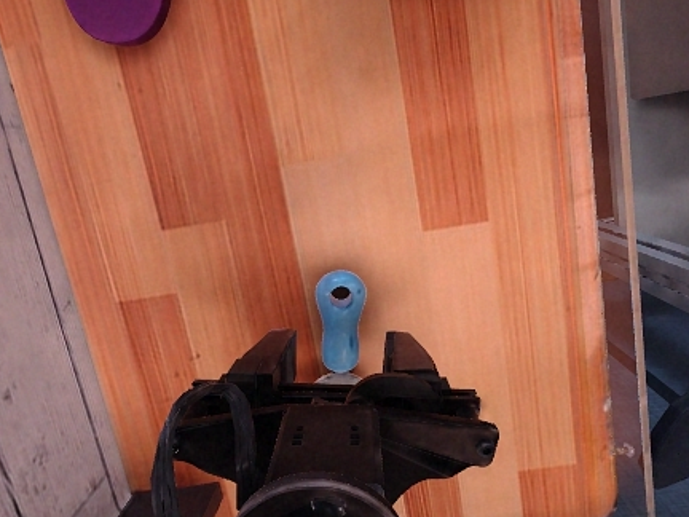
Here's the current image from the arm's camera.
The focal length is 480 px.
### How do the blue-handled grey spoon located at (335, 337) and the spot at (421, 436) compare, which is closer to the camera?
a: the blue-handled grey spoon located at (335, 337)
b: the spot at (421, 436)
b

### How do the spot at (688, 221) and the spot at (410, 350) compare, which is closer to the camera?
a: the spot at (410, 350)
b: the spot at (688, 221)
a

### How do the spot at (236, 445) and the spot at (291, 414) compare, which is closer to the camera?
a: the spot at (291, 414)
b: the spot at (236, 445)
b

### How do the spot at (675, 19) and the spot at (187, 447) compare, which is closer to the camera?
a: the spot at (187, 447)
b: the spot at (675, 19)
a

